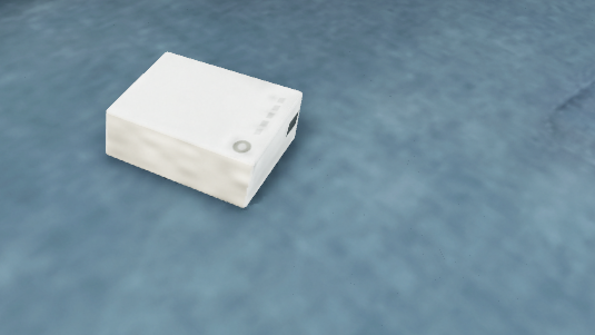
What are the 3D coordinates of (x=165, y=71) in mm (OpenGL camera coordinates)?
(-61, 44, -307)

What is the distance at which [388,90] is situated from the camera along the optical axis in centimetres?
34.7

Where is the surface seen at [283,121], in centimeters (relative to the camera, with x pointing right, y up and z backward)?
(-0.6, 1.9, -28.7)

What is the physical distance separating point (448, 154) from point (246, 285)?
0.119m

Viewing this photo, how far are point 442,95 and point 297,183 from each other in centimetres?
10.1

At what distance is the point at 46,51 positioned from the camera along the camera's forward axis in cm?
35.7

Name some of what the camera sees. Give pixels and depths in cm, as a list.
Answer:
- small white box [194,130]: 27.8 cm

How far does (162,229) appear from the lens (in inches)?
10.68

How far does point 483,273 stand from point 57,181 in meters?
0.180

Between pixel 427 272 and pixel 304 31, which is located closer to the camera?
pixel 427 272

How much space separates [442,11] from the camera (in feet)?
1.340

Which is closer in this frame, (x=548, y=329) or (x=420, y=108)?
(x=548, y=329)

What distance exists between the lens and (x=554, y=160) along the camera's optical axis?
1.031 feet

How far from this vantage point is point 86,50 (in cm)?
36.0

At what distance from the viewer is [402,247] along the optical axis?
271mm

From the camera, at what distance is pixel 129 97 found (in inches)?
11.50

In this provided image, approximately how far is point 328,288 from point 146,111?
4.23 inches
